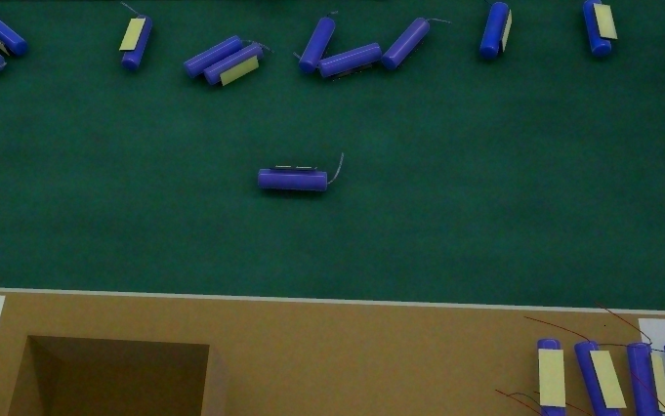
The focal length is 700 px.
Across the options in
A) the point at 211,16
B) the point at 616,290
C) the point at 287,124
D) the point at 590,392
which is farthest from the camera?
the point at 211,16

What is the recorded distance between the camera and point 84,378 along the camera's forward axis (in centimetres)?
59.4

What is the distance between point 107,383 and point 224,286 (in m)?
0.131

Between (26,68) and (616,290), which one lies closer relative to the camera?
(616,290)

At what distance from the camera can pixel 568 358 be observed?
0.602 metres

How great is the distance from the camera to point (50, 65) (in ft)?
2.510

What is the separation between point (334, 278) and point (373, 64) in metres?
0.249

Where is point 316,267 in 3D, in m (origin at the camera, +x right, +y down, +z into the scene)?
(-0.015, 0.054, 0.650)

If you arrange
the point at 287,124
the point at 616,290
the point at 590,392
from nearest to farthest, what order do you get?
the point at 590,392 → the point at 616,290 → the point at 287,124

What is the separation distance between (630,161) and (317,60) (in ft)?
1.060

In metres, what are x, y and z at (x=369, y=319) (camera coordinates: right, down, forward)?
(0.032, 0.097, 0.619)

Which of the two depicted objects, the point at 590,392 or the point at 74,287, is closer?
the point at 590,392

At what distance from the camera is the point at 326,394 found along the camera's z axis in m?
0.590

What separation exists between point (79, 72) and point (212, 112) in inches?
6.48

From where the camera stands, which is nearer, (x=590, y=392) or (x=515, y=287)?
(x=590, y=392)

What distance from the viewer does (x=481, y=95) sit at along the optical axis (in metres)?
0.735

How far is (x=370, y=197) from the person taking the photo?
68.2 cm

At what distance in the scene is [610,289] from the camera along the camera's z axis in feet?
2.089

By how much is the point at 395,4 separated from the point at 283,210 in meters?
0.286

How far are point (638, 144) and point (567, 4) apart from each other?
186 millimetres

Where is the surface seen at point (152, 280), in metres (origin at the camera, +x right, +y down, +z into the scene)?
(-0.167, 0.068, 0.645)

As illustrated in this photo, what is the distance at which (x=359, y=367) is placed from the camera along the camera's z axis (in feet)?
1.967

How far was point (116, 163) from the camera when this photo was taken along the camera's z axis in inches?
27.74
